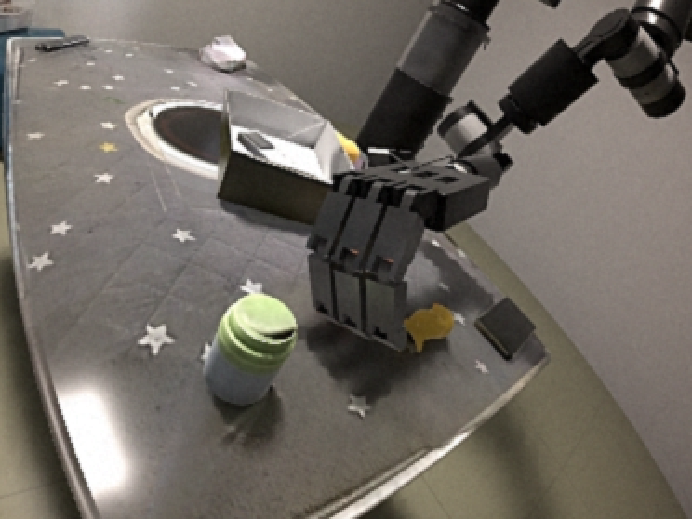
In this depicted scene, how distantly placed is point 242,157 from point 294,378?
266 mm

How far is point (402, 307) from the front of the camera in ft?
1.14

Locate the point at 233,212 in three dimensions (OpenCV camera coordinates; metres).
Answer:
(-0.136, -0.059, 0.498)

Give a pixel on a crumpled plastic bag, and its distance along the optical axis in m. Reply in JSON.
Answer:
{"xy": [224, 60], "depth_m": 0.945}

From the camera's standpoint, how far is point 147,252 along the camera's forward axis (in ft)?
1.25

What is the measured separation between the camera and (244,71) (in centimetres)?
104.9

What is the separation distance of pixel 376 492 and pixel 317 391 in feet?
0.33

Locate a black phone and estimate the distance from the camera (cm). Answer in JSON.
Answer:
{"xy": [505, 332], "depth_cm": 58.1}

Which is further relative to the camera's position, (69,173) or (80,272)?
(69,173)

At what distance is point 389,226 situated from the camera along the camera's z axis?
1.077ft

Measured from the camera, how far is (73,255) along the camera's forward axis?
0.33 metres

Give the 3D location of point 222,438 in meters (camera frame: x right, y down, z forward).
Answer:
(-0.089, 0.128, 0.272)

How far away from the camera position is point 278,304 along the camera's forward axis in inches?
11.73

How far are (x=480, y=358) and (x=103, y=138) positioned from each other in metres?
0.59

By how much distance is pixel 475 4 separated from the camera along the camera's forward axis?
2.658ft

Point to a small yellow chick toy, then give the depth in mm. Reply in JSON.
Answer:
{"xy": [436, 320], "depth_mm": 459}

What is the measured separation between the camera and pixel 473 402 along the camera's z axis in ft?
1.45

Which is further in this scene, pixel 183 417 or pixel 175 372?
pixel 175 372

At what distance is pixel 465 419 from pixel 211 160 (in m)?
0.48

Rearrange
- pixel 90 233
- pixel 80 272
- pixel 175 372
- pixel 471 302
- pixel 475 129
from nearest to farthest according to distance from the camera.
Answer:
1. pixel 175 372
2. pixel 80 272
3. pixel 90 233
4. pixel 475 129
5. pixel 471 302
